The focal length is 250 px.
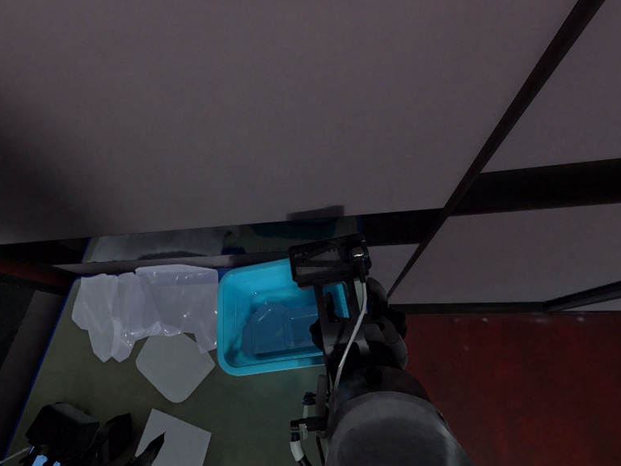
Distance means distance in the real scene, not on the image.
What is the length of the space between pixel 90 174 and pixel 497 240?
25.03 inches

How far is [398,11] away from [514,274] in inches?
31.33

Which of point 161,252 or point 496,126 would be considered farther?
point 161,252

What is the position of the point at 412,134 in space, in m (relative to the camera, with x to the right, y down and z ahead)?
(0.077, -0.077, 0.205)

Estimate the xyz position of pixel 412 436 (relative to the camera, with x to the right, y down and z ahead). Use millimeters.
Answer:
(62, 128, 165)

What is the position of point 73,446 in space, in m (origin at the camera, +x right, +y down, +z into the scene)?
(-0.260, 0.232, 0.246)

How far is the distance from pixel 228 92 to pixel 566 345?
4.562 ft

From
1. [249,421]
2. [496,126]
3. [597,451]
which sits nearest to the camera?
[496,126]

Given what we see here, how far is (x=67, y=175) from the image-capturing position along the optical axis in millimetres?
228

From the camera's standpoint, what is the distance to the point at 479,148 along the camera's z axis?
0.731ft

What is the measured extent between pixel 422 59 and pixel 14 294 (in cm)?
72.8

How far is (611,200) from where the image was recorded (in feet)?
1.275

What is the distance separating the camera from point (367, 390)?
0.172 m

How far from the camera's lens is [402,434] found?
6.48 inches

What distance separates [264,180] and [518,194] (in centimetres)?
34.5

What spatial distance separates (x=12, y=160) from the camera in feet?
0.678

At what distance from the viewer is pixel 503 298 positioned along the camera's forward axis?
3.349ft

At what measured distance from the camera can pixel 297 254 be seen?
0.219 m

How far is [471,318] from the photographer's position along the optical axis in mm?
1087

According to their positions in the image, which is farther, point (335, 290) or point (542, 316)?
point (542, 316)

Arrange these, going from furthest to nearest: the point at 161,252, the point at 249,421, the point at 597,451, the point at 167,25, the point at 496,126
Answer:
the point at 597,451 → the point at 161,252 → the point at 249,421 → the point at 496,126 → the point at 167,25

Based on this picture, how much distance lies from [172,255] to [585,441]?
1374 mm

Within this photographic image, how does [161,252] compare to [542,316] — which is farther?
[542,316]
